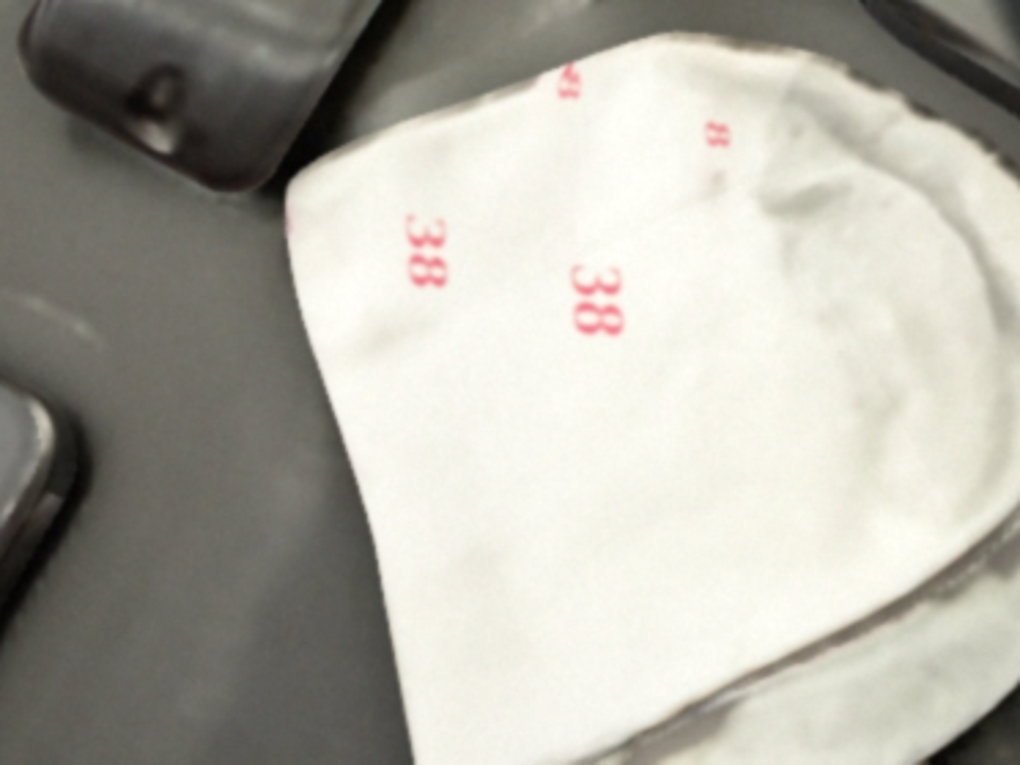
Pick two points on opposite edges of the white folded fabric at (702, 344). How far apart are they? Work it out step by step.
Actual size: about 10.7 cm
Edges: (627, 44), (782, 660)
Size in the image = sqrt((782 - 627)^2 + (660 - 44)^2) = 635 px
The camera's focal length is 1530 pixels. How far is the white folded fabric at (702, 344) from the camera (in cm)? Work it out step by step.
Depth = focal length * actual size / size in the image = 1530 * 10.7 / 635 = 25.8 cm
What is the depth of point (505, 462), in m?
0.24
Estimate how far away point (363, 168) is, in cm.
25.5
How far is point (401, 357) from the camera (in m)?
0.25
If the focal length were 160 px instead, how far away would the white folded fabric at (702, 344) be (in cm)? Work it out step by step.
Depth = focal length * actual size / size in the image = 160 * 10.7 / 635 = 2.7 cm
